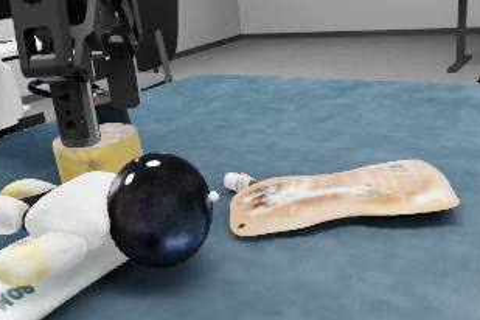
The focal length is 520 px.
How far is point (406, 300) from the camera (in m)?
0.318
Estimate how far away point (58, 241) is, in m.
0.326
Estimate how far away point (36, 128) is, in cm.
82.2
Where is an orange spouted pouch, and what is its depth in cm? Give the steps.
Position in the image: (319, 191)
Edge pixels: (230, 211), (448, 181)
Apparent size = sqrt((448 - 230)^2 + (211 - 181)^2) = 220 px
Actual size ≈ 18.4 cm
Depth = focal length * actual size / apparent size = 520 * 18.4 / 220 = 43.5 cm
